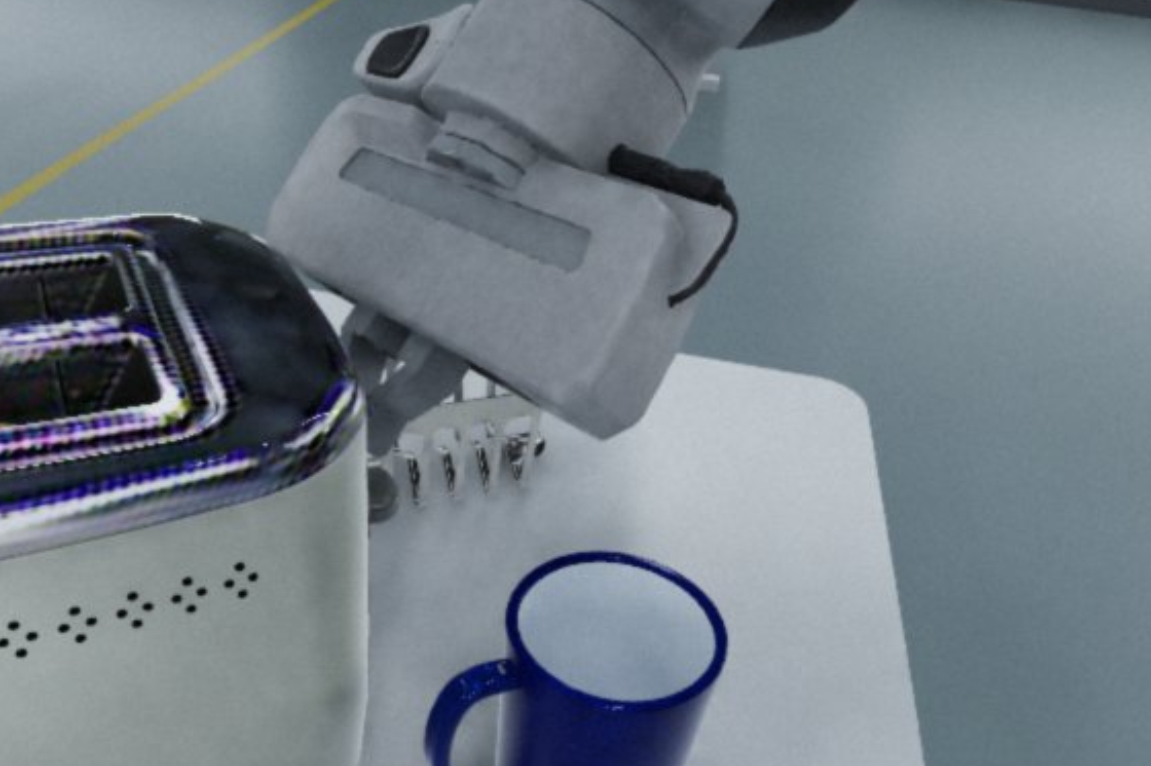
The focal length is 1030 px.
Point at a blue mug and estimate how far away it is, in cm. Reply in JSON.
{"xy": [601, 623], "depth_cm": 39.0}
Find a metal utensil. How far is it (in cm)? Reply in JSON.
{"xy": [523, 452], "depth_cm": 56.3}
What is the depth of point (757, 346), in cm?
209.2
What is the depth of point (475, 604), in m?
0.48
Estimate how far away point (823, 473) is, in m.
0.59
